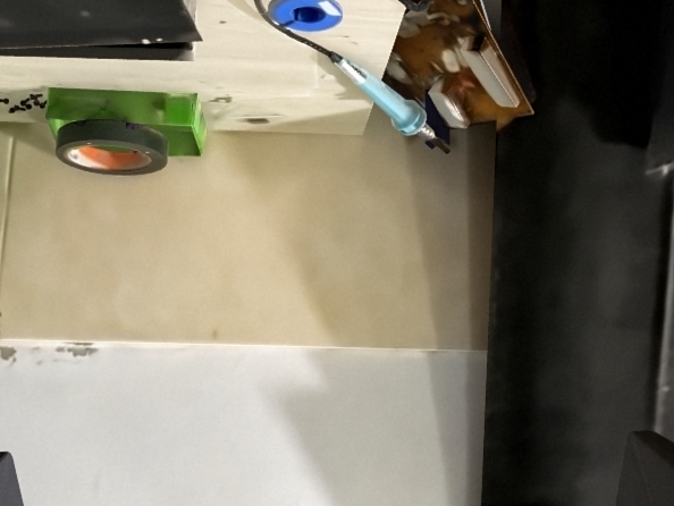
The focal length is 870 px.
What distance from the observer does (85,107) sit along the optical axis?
78.3 centimetres

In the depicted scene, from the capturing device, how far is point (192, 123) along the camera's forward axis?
31.08 inches

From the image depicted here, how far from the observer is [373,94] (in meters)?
0.75

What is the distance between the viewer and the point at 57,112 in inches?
30.64

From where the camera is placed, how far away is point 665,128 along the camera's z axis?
77.0 cm

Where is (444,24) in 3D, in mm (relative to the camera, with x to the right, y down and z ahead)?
(89, -192, 725)

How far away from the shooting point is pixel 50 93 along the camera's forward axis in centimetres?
78.2

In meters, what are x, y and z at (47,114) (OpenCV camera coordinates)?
(-0.265, -0.127, 0.777)

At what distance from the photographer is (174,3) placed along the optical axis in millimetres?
538

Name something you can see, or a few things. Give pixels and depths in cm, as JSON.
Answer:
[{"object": "green tray", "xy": [169, 111], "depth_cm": 79.1}, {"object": "light blue soldering iron", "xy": [403, 114], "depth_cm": 76.9}, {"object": "black tape roll", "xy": [78, 143], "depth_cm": 78.5}]

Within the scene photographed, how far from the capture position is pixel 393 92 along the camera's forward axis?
2.484ft
